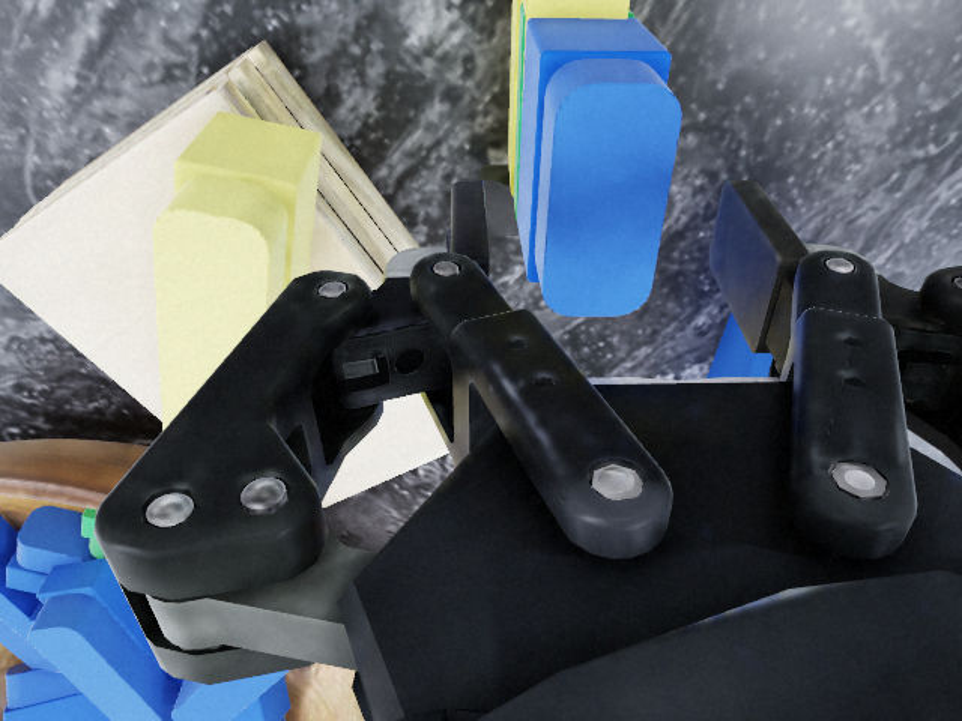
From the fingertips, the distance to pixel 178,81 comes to eighteen centimetres.
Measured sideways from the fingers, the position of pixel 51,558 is twenty-five centimetres to the left.
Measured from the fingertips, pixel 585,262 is two centimetres away.
